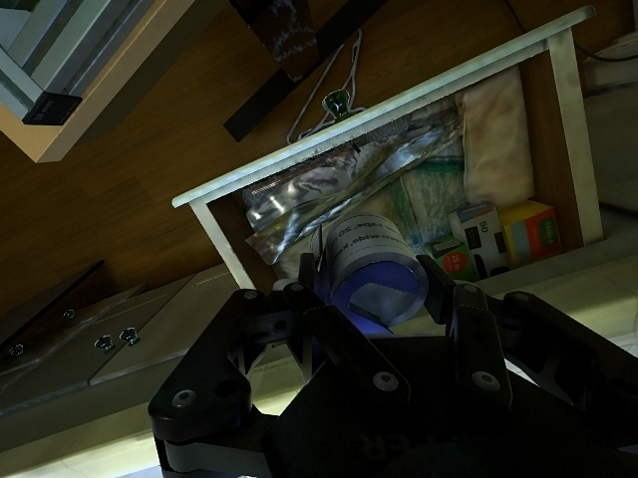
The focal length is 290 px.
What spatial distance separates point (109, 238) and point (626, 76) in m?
1.868

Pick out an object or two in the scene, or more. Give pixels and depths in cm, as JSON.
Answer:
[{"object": "crumpled shiny foil", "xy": [283, 229], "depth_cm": 39.9}]

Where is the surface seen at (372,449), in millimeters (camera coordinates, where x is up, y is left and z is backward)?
(-45, -11, -62)

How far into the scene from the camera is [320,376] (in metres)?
0.081

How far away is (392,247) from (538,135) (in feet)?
1.064

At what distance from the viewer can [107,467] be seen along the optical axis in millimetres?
356

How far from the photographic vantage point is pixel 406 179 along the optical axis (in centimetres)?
40.8

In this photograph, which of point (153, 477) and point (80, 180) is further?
point (80, 180)

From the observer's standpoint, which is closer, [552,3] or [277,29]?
[277,29]

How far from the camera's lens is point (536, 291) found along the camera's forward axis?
0.911 feet

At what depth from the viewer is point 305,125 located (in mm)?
1049

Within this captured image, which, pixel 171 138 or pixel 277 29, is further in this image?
pixel 171 138

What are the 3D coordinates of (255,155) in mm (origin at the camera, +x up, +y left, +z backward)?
(313, 238, -1093)

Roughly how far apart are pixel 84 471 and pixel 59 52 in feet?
1.514

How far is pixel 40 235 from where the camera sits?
1.257 m

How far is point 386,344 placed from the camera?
94 mm

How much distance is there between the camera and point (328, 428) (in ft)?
0.218

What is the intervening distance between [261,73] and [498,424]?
1.144 metres
